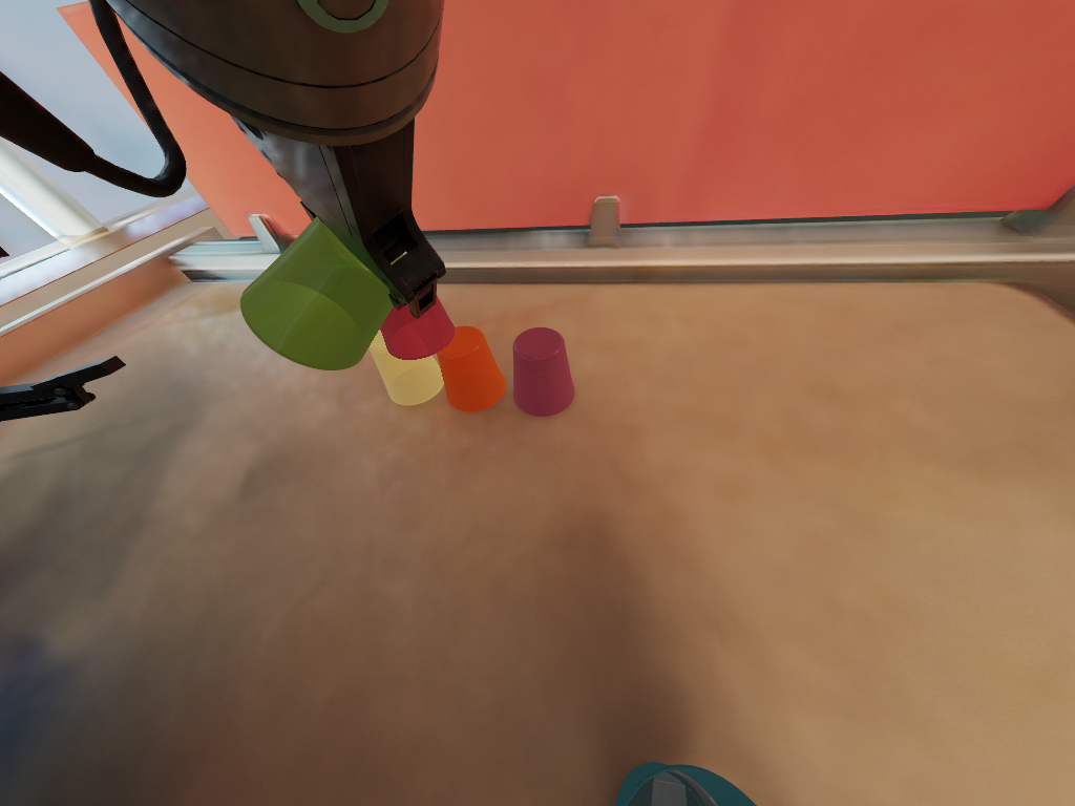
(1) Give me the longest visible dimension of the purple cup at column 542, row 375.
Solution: 10.0 centimeters
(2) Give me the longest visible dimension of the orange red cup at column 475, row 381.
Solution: 9.0 centimeters
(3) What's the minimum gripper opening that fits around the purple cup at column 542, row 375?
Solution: 6.2 centimeters
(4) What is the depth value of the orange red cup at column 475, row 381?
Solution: 35.1 centimeters
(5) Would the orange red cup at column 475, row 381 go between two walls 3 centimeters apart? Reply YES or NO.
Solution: NO
